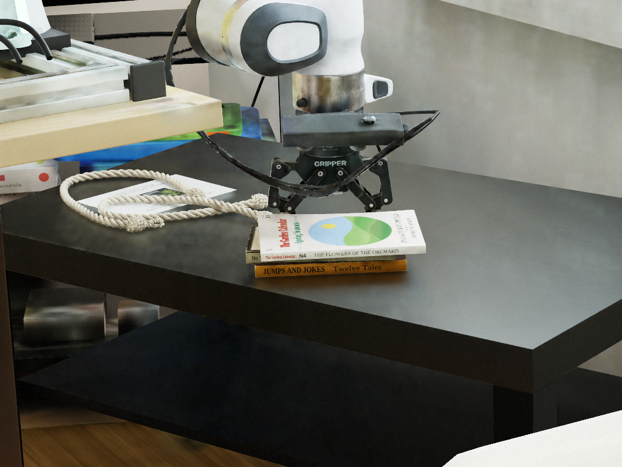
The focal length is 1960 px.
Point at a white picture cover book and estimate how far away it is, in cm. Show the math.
Position in the image: (316, 230)
Edges: (258, 237), (422, 233)
Apparent size = sqrt((422 - 258)^2 + (237 - 233)^2) = 164 px
Real size: about 19.3 cm
Depth = focal length * real size / apparent size = 1960 * 19.3 / 164 = 230.7 cm
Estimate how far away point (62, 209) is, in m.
2.626
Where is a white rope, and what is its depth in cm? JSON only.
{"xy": [128, 224], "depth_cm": 251.1}
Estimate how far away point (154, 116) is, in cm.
192.8
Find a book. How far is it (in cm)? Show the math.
Position in the image: (361, 266)
Edges: (255, 272), (406, 262)
Apparent size = sqrt((406 - 255)^2 + (272 - 262)^2) = 151 px
Real size: about 18.0 cm
Depth = focal length * real size / apparent size = 1960 * 18.0 / 151 = 233.6 cm
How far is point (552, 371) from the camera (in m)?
2.101
